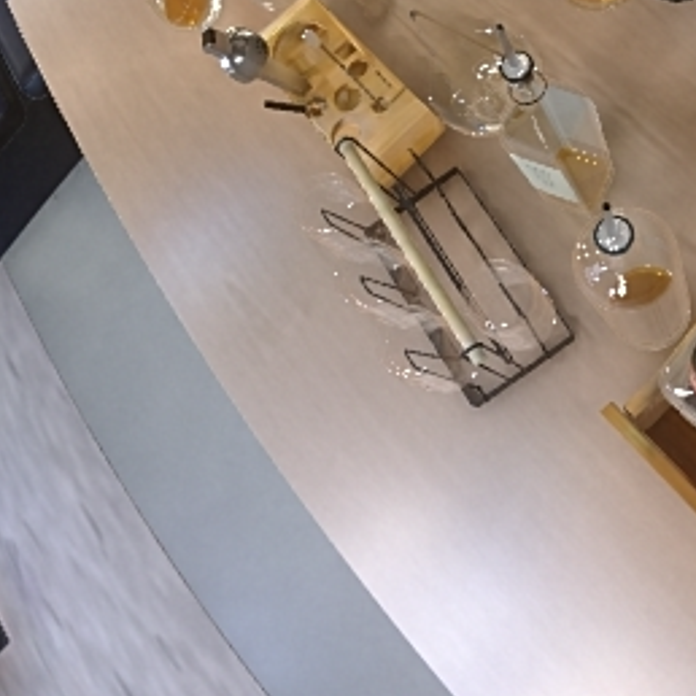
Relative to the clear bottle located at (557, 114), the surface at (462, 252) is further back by 236 mm.
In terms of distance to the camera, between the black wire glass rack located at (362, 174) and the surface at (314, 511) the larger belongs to the surface at (314, 511).
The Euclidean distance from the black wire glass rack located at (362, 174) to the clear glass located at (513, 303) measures 183 mm.
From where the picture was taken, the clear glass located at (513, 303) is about 646 mm away.
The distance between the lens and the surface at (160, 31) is 1115 mm.
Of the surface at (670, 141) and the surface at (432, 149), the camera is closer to the surface at (670, 141).
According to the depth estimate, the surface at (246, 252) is 972 mm from the camera.
